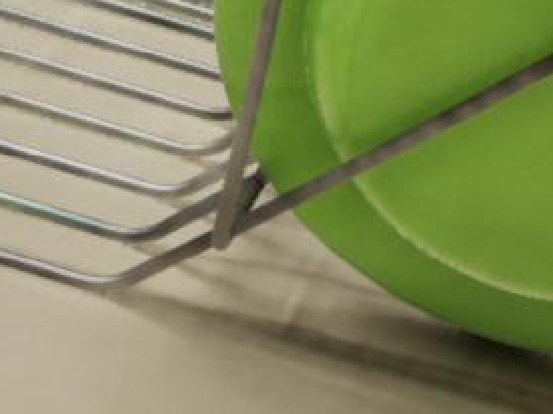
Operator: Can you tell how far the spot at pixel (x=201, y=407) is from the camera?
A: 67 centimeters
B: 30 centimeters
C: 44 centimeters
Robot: C
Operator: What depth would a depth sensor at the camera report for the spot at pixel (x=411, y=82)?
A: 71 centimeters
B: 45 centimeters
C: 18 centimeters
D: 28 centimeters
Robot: B
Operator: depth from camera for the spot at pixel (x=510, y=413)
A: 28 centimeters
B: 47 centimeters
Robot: B
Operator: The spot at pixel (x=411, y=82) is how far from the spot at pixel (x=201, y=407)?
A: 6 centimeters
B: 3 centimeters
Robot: A
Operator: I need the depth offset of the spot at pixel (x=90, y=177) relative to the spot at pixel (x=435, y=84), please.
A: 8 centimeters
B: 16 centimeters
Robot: A
